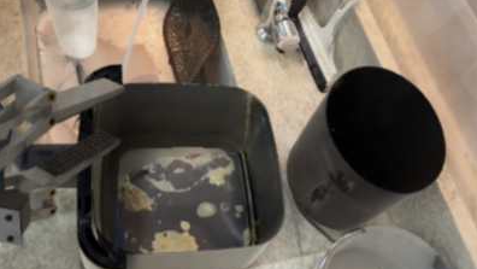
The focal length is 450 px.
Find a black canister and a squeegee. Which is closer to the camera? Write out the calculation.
Black canister: at (357, 183), depth ≈ 47.6 cm
Squeegee: at (311, 30), depth ≈ 73.3 cm
Compare the depths: 47.6 < 73.3
Closer to the camera: black canister
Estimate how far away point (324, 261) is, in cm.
49.8
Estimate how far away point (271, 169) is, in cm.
52.8
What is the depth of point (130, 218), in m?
0.554
